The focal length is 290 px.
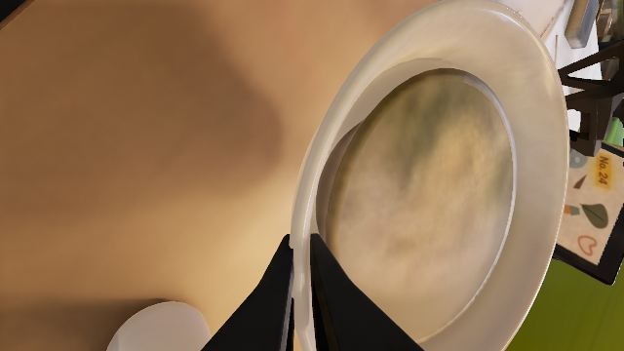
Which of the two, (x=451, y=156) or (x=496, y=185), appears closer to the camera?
(x=451, y=156)

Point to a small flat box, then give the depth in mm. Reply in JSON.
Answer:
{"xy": [574, 37], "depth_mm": 499}

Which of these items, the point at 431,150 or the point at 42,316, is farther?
the point at 42,316

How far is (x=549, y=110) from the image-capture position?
170mm

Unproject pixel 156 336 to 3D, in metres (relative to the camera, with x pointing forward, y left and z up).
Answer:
(0.179, 0.096, -0.099)

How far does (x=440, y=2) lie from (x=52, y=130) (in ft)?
0.67

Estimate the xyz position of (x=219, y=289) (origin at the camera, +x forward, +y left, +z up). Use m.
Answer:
(0.238, 0.075, -0.093)

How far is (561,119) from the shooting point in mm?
171

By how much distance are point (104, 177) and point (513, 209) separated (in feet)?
0.87

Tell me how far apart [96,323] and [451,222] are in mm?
235

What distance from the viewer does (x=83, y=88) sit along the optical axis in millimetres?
167

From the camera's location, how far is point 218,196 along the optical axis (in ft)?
0.73

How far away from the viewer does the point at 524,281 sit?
7.47 inches

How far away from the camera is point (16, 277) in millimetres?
167

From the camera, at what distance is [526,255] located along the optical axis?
0.19 meters

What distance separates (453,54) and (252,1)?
0.476ft

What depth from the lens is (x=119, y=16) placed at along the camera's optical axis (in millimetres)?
170

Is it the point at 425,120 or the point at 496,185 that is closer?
the point at 425,120
